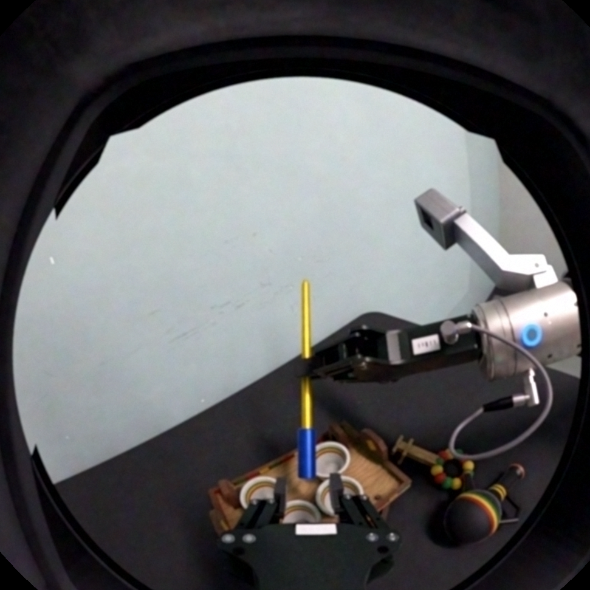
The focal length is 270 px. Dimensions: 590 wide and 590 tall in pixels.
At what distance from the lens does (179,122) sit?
1.169 ft

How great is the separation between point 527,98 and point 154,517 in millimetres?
488

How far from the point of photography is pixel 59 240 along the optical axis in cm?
29.0

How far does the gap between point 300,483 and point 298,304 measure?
16.03 inches

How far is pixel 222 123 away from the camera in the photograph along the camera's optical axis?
400mm

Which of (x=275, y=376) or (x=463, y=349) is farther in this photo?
(x=275, y=376)

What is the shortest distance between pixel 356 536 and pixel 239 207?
478 millimetres

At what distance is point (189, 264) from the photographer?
0.432 m

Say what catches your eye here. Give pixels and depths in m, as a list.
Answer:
- beaded ring (448,483): 0.245 m
- round-bodied container (467,528): 0.161 m
- long yellow rod (305,462): 0.182 m

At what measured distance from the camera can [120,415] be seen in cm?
39.6

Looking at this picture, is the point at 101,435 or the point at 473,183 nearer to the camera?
the point at 101,435

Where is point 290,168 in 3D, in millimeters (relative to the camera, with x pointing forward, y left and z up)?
(506, 10, 255)

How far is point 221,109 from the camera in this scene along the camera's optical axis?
0.391 meters

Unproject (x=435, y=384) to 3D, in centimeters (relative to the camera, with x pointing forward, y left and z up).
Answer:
(43.1, -25.5, -16.4)

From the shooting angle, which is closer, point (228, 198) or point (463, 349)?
point (463, 349)

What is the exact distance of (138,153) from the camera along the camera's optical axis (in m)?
0.333

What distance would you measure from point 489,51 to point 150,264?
0.454 m

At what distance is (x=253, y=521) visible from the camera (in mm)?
128
